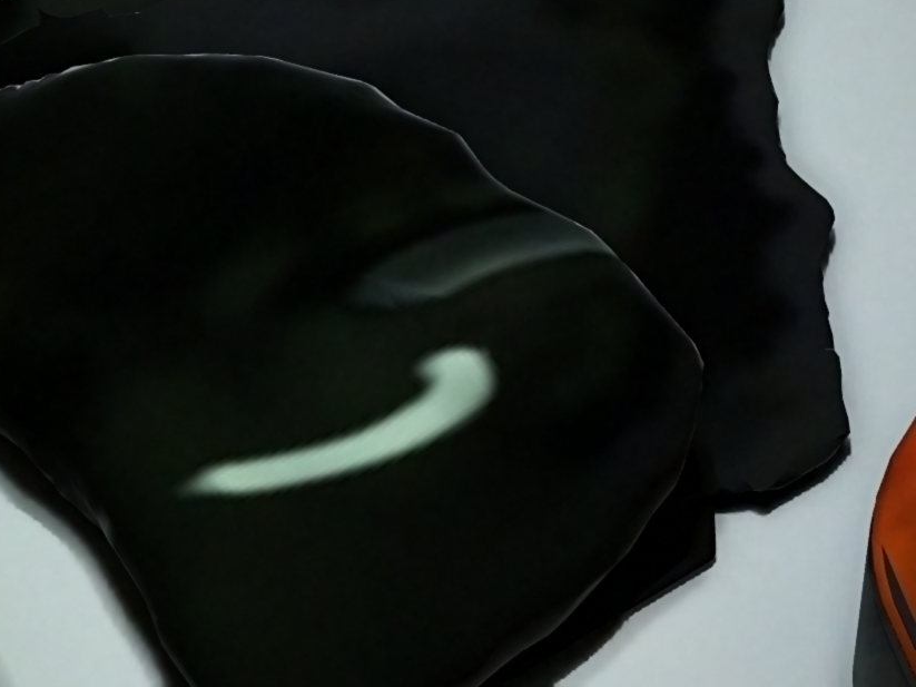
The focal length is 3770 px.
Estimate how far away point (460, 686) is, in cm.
49.0
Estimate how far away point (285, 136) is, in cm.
50.8
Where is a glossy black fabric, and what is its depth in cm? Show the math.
Pixel: (440, 447)
Edge pixels: (56, 487), (456, 133)
Apparent span = √((456 − 56)² + (487 − 133)²) = 534 px
Actual span ≈ 7.2 cm
Depth = focal length × actual span ÷ apparent span = 3770 × 7.2 ÷ 534 = 50.8 cm
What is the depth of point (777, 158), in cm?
54.2
